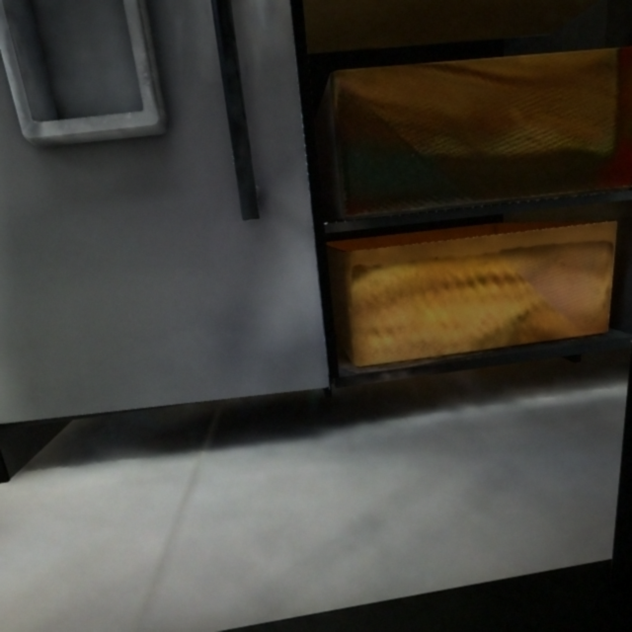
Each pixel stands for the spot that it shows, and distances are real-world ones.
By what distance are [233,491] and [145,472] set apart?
10.3 centimetres

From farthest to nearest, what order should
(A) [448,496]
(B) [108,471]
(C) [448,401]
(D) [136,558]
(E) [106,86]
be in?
(C) [448,401] → (B) [108,471] → (E) [106,86] → (A) [448,496] → (D) [136,558]

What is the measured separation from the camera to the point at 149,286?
350 mm

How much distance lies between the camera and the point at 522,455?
0.34m

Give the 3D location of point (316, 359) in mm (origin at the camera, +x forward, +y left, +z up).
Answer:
(373, 0, -42)

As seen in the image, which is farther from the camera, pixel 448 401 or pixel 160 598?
pixel 448 401

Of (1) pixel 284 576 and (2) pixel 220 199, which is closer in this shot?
(1) pixel 284 576

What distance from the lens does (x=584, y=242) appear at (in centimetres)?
40.4

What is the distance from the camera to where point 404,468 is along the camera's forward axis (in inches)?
13.52

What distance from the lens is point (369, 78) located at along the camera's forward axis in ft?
1.10

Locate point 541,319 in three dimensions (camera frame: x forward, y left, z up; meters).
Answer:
(0.419, -0.244, -0.004)

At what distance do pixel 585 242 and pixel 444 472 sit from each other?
0.28m

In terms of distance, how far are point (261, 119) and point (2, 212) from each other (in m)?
0.23

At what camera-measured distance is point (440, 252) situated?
390 mm

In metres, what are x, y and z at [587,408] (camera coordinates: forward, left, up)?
(0.408, -0.285, -0.097)

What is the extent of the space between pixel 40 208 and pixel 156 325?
0.14 meters

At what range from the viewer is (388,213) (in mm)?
366

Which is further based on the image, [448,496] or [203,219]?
[203,219]

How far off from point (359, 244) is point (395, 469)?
0.36m

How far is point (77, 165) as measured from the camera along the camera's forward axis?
1.063ft

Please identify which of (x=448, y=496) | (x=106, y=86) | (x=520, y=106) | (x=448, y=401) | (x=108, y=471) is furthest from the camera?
(x=448, y=401)

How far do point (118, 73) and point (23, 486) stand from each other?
15.43 inches

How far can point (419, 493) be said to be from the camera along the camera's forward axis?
31.1 centimetres
